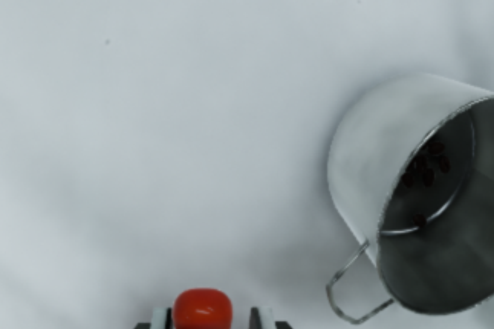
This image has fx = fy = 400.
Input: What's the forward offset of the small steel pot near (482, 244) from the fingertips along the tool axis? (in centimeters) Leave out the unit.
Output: 2.7
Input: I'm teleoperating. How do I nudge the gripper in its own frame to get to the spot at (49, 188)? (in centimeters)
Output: 7.9 to the left, 2.5 up and 6.6 forward
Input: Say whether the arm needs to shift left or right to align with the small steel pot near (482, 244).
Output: right
